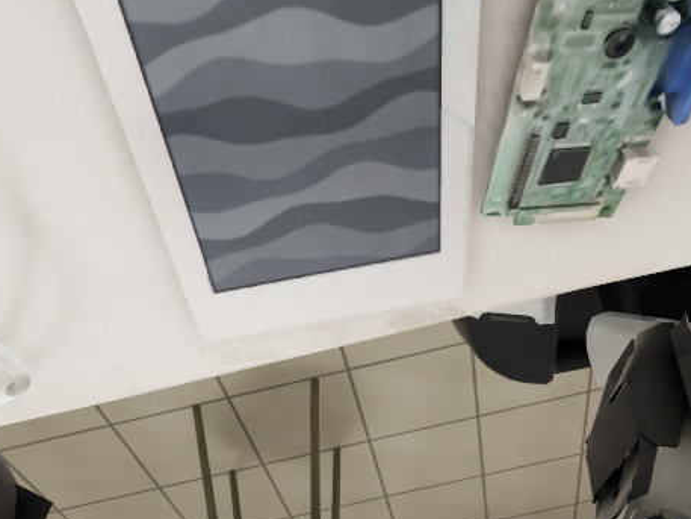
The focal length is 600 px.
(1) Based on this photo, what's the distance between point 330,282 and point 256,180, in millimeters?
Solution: Around 53 mm, point to point.
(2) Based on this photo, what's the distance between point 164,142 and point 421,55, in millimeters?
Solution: Around 85 mm, point to point.
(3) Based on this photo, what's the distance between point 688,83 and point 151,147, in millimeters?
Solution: Around 167 mm, point to point.
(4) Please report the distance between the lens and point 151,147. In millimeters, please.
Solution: 192 mm.
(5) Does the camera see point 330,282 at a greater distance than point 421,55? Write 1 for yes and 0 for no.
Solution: 1
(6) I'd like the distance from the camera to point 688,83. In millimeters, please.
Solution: Roughly 192 mm.
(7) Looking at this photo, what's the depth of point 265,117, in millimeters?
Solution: 193 mm, roughly.
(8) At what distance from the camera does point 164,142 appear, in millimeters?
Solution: Roughly 192 mm from the viewpoint.
